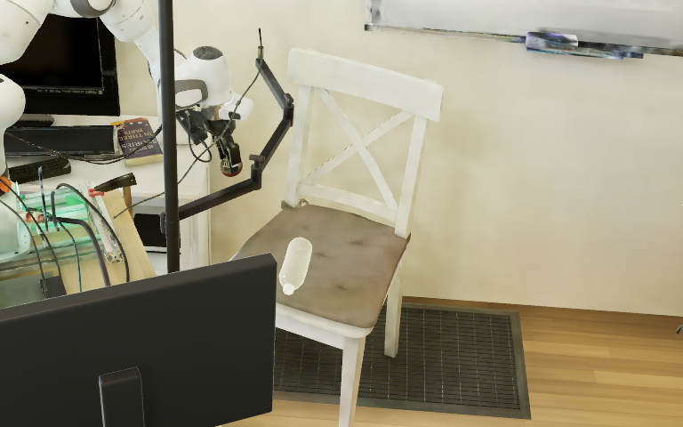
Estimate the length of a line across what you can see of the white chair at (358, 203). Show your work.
Physical size: about 37.0 cm
Edge pixels: (285, 190), (413, 214)
Size in the image = sqrt((413 - 285)^2 + (214 - 190)^2) = 130 px
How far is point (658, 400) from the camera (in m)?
3.23
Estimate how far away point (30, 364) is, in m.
1.56
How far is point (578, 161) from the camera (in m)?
3.20
